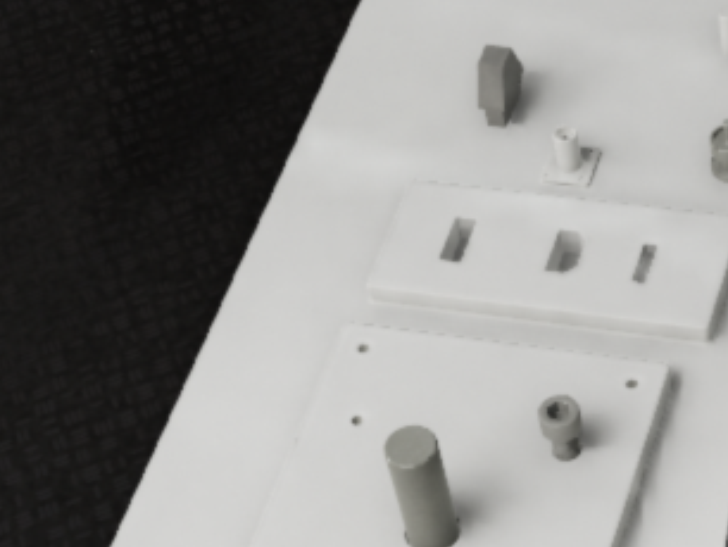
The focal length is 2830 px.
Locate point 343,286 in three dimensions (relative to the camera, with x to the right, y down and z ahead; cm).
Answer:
(-0.7, 0.4, 94.8)

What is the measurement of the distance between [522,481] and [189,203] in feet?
0.629

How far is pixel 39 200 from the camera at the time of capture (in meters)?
1.011

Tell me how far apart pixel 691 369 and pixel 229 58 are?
24.0 centimetres

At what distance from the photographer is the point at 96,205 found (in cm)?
100.5

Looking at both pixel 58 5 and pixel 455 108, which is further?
pixel 58 5

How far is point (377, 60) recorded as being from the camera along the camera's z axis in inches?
40.15

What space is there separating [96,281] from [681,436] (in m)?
0.222

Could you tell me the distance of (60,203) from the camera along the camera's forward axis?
1.009 metres

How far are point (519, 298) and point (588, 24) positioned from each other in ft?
0.454

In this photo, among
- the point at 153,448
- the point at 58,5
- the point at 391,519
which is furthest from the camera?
the point at 58,5

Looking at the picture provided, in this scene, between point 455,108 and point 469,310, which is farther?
point 455,108

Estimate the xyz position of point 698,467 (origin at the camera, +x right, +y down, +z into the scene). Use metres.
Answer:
(0.103, 0.060, 0.869)

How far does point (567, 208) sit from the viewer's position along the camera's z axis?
94.2 cm

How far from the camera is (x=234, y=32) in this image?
105.4 cm

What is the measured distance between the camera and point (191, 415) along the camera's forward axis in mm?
921

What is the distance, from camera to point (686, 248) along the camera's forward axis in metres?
0.920

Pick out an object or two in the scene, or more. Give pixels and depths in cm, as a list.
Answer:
- larger gray peg (415, 479): 83.0 cm
